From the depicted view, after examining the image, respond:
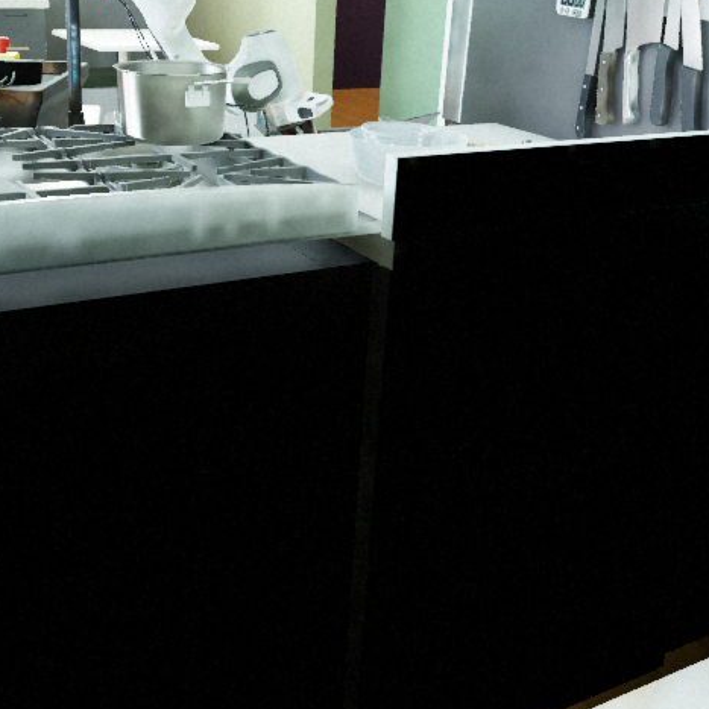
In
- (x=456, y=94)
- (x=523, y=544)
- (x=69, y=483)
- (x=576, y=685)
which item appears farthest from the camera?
(x=456, y=94)

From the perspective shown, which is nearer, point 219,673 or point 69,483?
point 69,483

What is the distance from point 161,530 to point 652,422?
815mm

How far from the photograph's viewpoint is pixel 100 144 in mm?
1392

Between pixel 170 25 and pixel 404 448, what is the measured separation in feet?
2.891

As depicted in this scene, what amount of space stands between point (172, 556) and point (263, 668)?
10.22 inches

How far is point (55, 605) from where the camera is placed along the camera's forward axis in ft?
3.772

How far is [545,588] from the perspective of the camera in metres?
1.597

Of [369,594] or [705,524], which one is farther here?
[705,524]

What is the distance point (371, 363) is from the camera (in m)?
1.273

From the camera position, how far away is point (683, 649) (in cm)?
192.5

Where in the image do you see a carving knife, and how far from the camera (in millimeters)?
(668, 46), 1596 millimeters

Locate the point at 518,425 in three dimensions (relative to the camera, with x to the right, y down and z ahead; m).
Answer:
(0.235, 0.102, 1.423)

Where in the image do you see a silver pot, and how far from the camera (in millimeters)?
(173, 91), 1367 millimeters

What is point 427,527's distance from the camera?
4.597 feet

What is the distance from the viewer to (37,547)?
43.64 inches

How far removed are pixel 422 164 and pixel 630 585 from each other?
3.025 ft

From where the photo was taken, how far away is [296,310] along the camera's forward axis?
117.7 centimetres

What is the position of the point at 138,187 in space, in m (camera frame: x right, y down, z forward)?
(-0.267, -0.207, 1.198)
